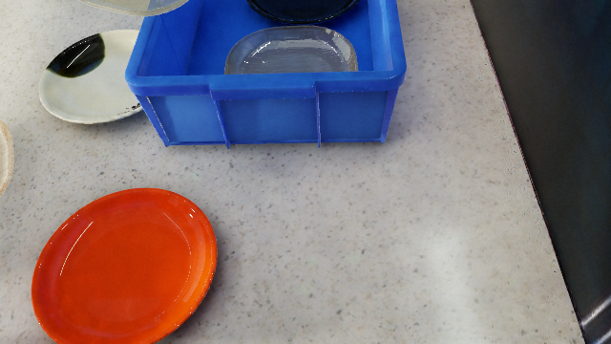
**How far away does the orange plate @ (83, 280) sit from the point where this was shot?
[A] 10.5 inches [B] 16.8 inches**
[B] 16.8 inches

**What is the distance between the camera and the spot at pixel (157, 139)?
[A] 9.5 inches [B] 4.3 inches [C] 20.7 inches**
[C] 20.7 inches

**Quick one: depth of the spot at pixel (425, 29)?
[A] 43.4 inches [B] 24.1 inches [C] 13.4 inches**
[B] 24.1 inches

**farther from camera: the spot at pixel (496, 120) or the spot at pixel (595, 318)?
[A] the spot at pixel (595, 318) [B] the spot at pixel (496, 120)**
[B] the spot at pixel (496, 120)

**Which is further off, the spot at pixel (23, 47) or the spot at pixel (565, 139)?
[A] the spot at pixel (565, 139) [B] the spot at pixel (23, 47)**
[B] the spot at pixel (23, 47)

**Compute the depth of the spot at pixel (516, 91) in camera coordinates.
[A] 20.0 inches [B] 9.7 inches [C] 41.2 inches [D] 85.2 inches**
[A] 20.0 inches

